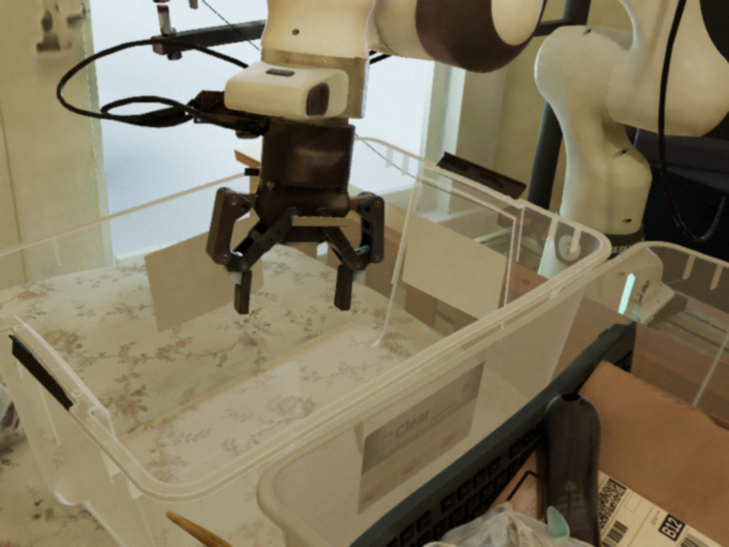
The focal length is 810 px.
Next, the distance between the spot at x=579, y=200 and the spot at x=316, y=168. (in cm)
about 54.5 centimeters
The spot at x=551, y=386 and the spot at x=3, y=218: distance, in cm?
about 92.8 centimeters
Which is the far one, the spot at x=67, y=105 or the spot at x=3, y=218?
the spot at x=3, y=218
